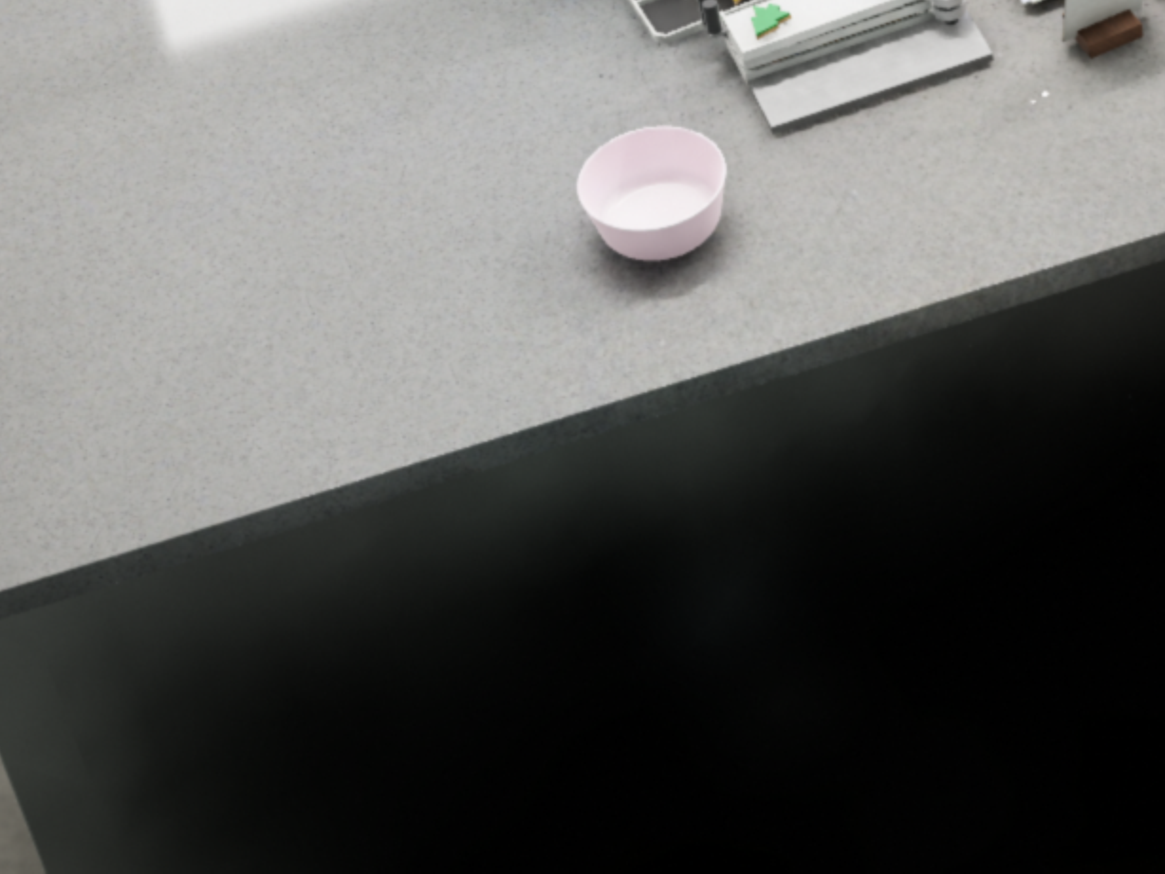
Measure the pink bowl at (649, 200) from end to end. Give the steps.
True span ~ 11.8 cm
Opposite edges: (577, 193), (722, 193)
Apparent span = 722 - 577 = 145 px
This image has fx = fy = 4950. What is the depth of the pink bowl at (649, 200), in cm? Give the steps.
Distance = focal length * true span / apparent span = 4950 * 11.8 / 145 = 402.8 cm
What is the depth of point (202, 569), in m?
3.84
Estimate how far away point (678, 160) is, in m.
3.95
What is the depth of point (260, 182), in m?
4.05
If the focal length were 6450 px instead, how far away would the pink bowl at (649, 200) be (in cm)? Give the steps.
Distance = focal length * true span / apparent span = 6450 * 11.8 / 145 = 524.9 cm
